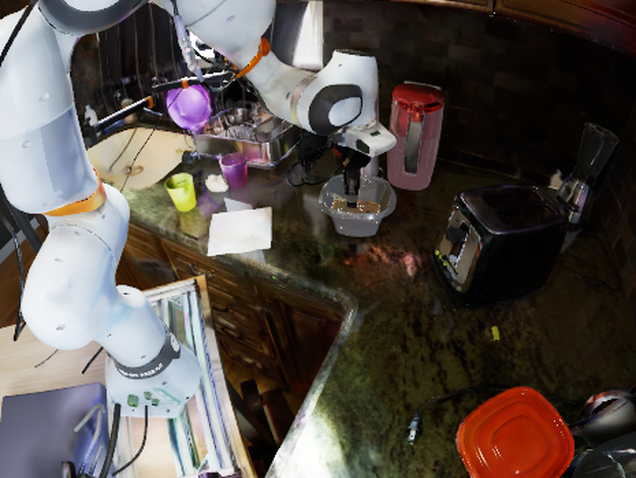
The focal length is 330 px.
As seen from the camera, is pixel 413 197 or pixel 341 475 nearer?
pixel 341 475

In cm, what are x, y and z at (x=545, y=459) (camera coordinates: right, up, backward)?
(28.0, -29.6, -28.2)

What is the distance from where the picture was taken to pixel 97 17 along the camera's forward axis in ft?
0.555

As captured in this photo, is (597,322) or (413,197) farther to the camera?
(413,197)

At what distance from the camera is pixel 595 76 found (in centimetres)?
59.0

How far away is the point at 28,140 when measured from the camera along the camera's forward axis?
208mm

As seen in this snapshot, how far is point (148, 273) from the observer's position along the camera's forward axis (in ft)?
3.808

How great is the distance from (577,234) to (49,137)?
1.086 m

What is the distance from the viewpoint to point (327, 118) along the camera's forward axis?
0.475 m

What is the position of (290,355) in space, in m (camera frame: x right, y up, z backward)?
(-0.093, -0.367, -0.993)

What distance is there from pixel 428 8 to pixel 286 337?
3.363 ft

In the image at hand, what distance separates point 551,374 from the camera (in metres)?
0.446

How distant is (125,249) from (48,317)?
1.034 metres

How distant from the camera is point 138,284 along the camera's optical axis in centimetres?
133.9

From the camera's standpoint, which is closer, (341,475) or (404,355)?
(341,475)

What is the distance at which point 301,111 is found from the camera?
1.569 feet

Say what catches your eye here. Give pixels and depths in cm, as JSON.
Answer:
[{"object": "black toaster", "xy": [479, 241], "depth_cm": 49.0}, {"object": "metal dish rack", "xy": [285, 137], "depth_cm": 96.1}, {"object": "white paper sheet", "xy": [227, 226], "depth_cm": 80.6}, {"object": "lunchbox lid", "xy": [512, 456], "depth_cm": 29.6}, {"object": "water pitcher", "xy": [416, 132], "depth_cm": 69.6}, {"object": "clear plastic lunchbox container", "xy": [368, 225], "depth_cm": 71.5}]

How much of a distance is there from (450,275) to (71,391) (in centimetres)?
84.0
